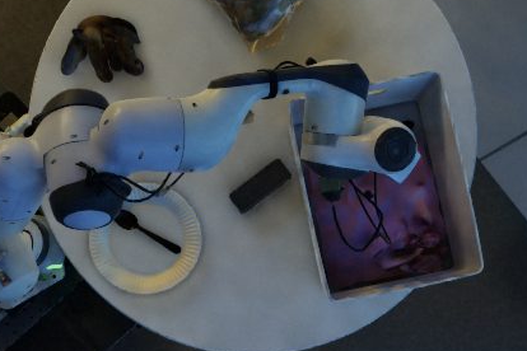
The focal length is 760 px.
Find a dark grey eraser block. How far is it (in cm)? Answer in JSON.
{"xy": [275, 179], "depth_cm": 151.8}
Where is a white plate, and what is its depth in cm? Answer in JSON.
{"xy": [162, 272], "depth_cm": 153.2}
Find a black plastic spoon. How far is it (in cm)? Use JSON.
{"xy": [126, 224], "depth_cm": 153.3}
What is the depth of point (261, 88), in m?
1.131
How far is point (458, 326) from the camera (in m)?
2.639
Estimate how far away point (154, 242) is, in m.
1.534
